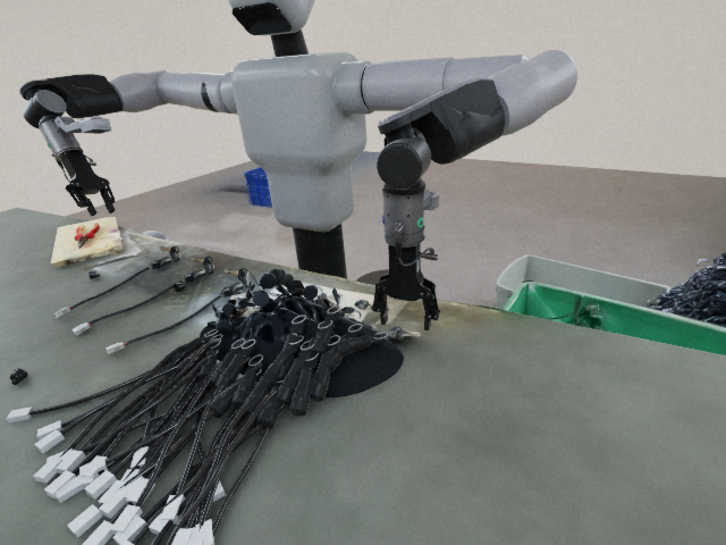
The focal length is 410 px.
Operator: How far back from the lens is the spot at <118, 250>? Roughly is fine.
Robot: That's 43 inches.
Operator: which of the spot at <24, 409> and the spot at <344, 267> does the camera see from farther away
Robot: The spot at <344, 267>, I'd say.
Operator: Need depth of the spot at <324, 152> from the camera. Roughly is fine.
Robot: About 34 inches from the camera.
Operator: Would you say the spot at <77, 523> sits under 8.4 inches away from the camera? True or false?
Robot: False
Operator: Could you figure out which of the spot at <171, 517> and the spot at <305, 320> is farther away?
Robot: The spot at <305, 320> is further.
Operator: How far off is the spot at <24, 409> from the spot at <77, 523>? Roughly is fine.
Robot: Estimated: 10 inches.
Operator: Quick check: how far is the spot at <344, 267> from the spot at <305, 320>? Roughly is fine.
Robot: Looks like 20 inches.
